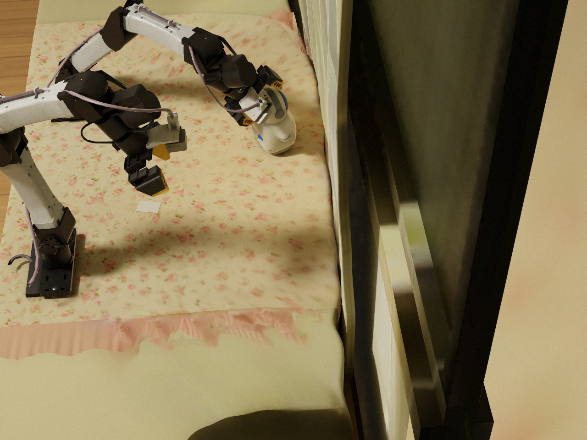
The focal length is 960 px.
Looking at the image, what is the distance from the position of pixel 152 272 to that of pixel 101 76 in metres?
0.551

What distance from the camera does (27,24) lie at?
378.0 cm

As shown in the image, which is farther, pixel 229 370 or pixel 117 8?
pixel 117 8

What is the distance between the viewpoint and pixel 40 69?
108.32 inches

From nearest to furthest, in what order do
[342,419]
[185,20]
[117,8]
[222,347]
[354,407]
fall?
[342,419]
[222,347]
[117,8]
[354,407]
[185,20]

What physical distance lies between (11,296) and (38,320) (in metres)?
0.105

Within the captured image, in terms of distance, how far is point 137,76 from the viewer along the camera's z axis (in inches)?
107.56

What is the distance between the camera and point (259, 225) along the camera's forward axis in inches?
91.15

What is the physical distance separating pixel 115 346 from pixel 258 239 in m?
0.433

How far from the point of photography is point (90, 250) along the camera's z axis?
2.277m

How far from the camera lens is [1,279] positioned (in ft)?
7.263

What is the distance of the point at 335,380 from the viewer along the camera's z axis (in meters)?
1.988

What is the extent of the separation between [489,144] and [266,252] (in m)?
1.141

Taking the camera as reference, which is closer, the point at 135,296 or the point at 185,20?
the point at 135,296

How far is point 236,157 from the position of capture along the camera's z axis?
8.146ft

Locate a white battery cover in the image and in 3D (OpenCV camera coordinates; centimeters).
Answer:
[152,208], at (-34.5, -2.9, 236.6)

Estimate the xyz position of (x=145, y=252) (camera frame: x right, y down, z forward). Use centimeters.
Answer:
(-34.9, 7.6, 226.8)

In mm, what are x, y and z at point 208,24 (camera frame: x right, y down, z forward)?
(-252, -582, 2869)
